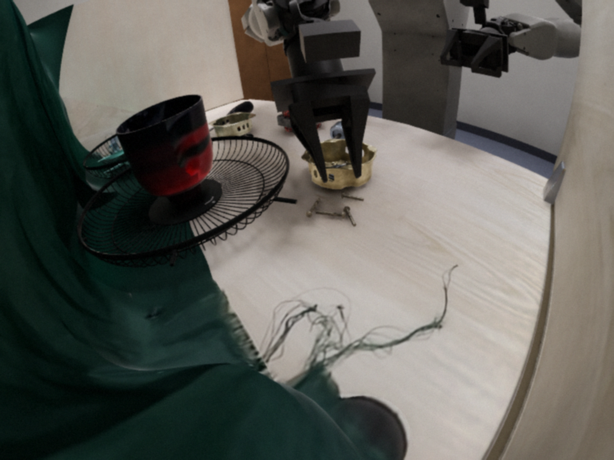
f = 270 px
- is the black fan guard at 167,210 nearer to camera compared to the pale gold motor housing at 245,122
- Yep
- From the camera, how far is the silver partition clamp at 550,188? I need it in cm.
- 26.8 centimetres
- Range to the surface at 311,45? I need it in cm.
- 16.5 centimetres
